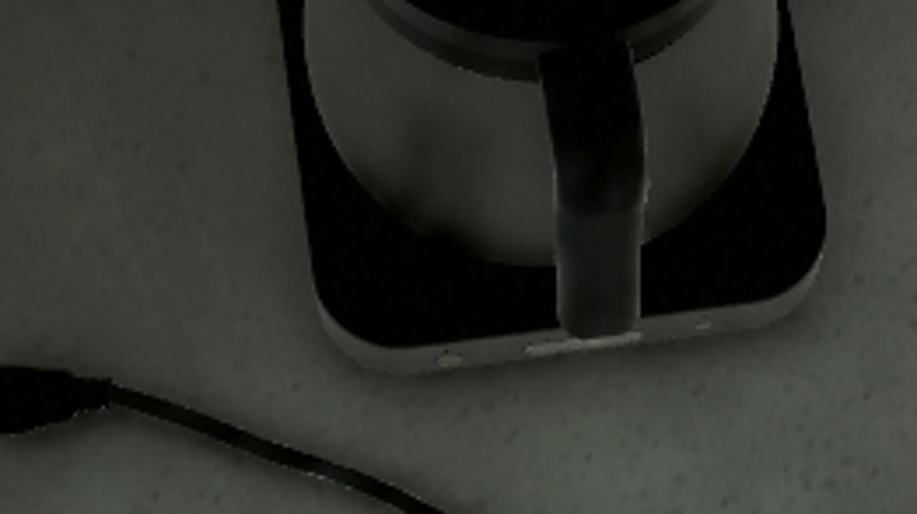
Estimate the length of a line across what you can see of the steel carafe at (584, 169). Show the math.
True size ~ 12.3 cm
Edge pixels: (350, 169), (730, 169)
Size in pixels = 730 - 350 = 380 px
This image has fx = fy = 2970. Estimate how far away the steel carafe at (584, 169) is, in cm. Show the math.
Distance = focal length * true size / size in pixels = 2970 * 12.3 / 380 = 96.1 cm
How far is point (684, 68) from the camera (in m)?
0.884
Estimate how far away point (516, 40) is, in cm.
82.8
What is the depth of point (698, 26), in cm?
86.8
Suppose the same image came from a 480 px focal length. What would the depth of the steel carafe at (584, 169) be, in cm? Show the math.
Distance = focal length * true size / size in pixels = 480 * 12.3 / 380 = 15.5 cm
